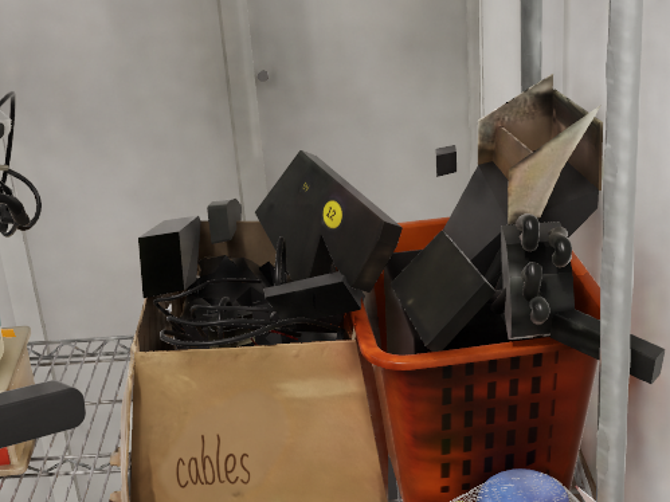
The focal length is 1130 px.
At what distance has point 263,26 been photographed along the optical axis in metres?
1.893

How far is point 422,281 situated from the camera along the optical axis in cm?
106.2

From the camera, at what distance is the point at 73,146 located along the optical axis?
6.448 feet

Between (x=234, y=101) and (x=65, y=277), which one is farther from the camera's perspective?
(x=65, y=277)

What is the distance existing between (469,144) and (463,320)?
1025 mm

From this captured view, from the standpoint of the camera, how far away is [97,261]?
2.060m

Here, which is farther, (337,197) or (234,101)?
(234,101)

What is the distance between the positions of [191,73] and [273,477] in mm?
977

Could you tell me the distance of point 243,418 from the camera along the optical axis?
3.580 ft

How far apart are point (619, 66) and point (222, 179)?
4.063 feet

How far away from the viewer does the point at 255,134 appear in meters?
1.968

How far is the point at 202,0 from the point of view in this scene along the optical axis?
187.0 cm

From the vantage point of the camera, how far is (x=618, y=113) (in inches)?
33.54

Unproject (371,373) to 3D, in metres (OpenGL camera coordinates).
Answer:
(0.037, -0.126, -1.153)

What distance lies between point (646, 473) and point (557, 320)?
0.239 m

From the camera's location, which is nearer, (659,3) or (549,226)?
(659,3)

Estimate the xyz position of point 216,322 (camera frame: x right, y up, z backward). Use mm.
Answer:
(-110, -67, -1045)
